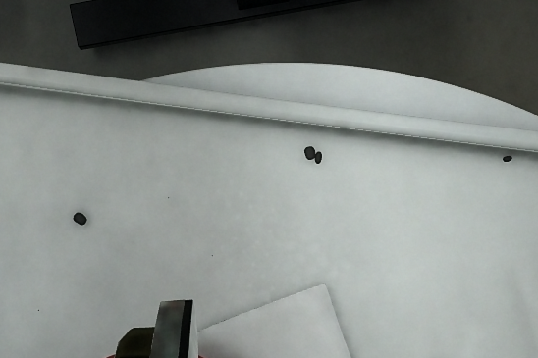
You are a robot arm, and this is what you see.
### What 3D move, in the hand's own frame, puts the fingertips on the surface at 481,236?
Using the gripper's own axes, the move from the fingertips to the surface at 481,236 is 14.7 centimetres right, 12.3 centimetres down and 38.5 centimetres forward.

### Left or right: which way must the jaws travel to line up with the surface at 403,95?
For the surface at 403,95, it's right.

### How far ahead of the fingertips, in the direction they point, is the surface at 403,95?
42.6 centimetres in the pointing direction.

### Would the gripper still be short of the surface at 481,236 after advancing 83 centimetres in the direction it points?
no

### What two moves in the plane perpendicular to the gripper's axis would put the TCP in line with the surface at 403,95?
The gripper should go 9.2 centimetres right and 2.7 centimetres down.

